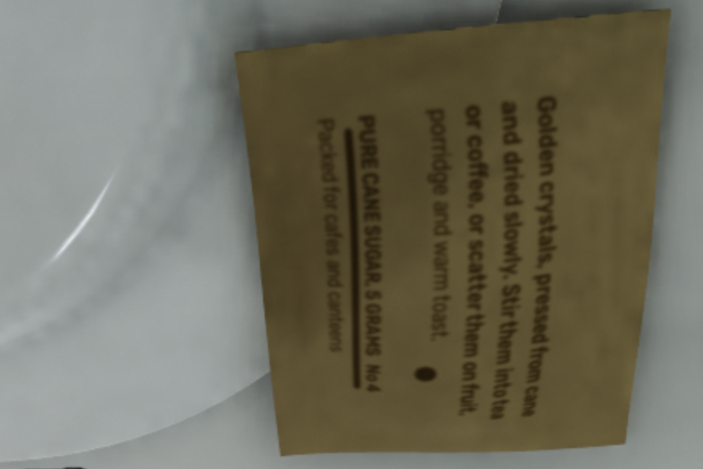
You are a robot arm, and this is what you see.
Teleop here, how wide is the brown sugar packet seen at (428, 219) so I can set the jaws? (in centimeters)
It's about 4.8 centimeters across.
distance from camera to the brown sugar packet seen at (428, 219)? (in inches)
It's roughly 3.4 inches from the lens.
